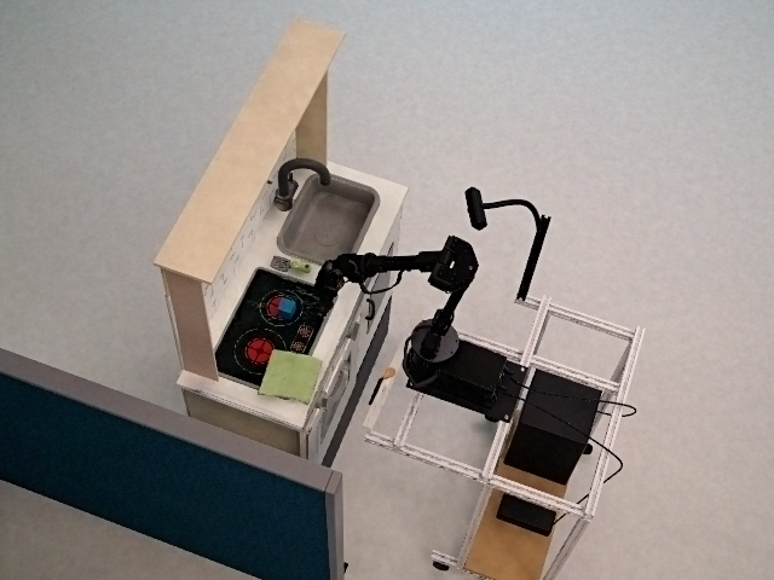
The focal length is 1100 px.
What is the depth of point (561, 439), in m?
2.63
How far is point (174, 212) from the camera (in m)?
3.32
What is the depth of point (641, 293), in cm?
326.2
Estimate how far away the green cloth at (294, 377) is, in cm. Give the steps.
Physical size ≈ 10.7 cm
Endpoints: (266, 369), (315, 384)
Size in the image = √((315 − 266)² + (384 − 369)²) = 51 px
Distance from the camera = focal length × physical size ÷ size in the image = 1100 × 10.7 ÷ 51 = 230.8 cm
